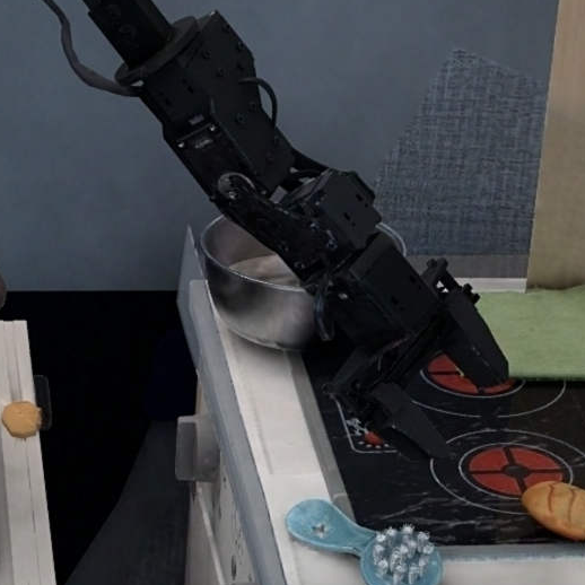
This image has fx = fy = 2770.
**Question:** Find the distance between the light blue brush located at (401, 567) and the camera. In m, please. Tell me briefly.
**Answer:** 1.36 metres or so.

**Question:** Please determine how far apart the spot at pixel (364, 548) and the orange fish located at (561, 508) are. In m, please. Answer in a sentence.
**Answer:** It's about 0.11 metres.

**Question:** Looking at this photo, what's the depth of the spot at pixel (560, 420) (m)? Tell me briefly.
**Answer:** 1.55 metres from the camera.

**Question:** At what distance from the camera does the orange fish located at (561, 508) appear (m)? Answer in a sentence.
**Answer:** I'd estimate 1.42 metres.

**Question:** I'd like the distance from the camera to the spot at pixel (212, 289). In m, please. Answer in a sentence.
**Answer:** I'd say 1.60 metres.

